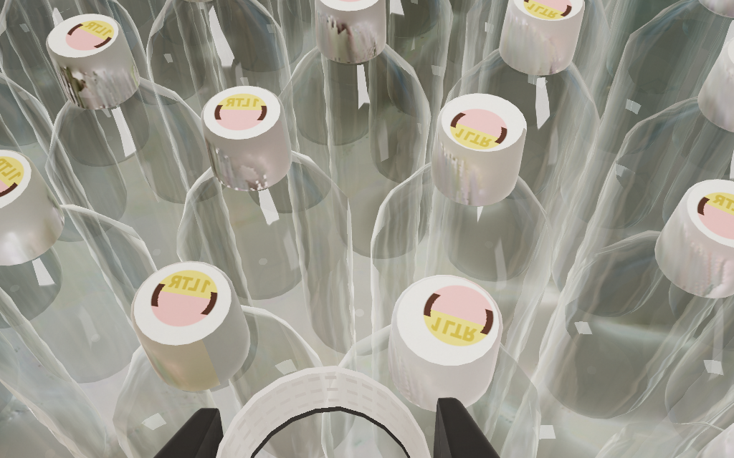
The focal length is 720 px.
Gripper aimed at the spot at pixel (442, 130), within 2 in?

yes

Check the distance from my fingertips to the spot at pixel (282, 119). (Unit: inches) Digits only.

5.7

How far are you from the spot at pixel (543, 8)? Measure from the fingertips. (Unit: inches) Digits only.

7.9

